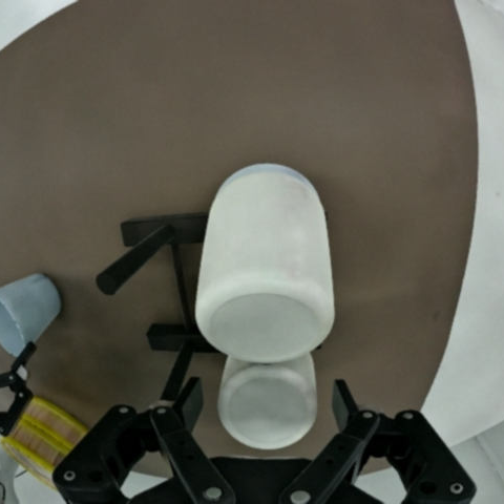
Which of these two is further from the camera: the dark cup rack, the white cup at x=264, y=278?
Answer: the dark cup rack
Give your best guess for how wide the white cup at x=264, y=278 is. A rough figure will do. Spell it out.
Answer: six centimetres
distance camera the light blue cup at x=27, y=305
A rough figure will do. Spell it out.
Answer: eighteen centimetres
